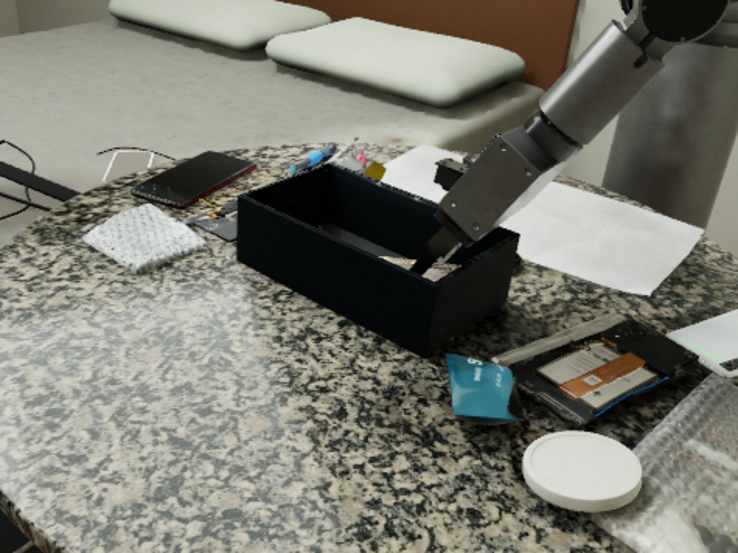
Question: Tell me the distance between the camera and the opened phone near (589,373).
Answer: That's 63.9 cm.

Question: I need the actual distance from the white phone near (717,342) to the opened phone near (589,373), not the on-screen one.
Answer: I get 14.9 cm.

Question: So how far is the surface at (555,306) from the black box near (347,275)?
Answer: About 21.1 cm, straight-line.

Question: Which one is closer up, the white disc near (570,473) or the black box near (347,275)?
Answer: It's the white disc.

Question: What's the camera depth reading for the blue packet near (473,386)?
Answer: About 58.7 cm from the camera.

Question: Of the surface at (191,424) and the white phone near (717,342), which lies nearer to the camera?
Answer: Pretty sure it's the surface at (191,424).

